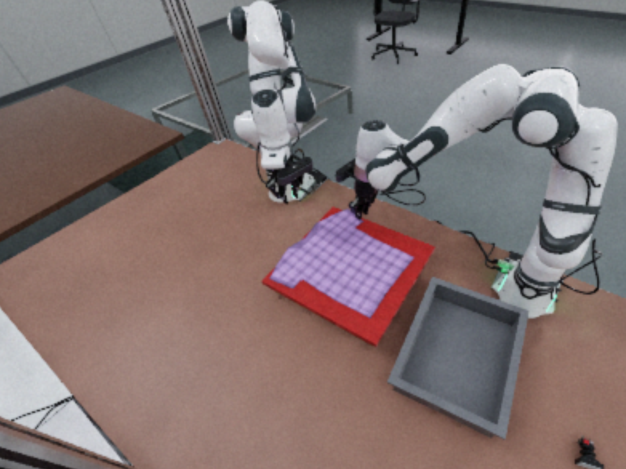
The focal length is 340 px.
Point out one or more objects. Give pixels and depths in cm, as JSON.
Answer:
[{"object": "board", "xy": [396, 240], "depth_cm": 121.2}, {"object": "tub", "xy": [476, 338], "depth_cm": 98.9}, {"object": "small black gadget", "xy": [586, 456], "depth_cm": 72.9}]

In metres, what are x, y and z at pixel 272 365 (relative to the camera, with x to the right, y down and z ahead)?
(-0.113, 0.394, 1.035)

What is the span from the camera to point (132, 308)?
126.0 cm

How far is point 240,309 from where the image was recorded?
1.191m

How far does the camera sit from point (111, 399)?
104.1 cm

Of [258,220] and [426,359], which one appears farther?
[258,220]

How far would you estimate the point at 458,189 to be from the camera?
2.599 m

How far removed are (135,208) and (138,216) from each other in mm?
67

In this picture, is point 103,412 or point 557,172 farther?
point 103,412

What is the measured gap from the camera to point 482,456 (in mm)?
789

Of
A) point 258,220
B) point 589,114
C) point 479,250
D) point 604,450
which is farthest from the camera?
point 258,220

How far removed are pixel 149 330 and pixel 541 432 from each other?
1191 mm

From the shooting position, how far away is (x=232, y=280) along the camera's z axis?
1.283 m

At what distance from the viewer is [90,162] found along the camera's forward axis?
6.524ft

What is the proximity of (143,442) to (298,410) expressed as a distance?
0.410 m

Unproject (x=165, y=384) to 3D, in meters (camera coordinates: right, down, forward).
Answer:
(-0.422, 0.441, 1.046)

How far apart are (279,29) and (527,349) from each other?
1230 mm

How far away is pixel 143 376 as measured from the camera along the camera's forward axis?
1.074m
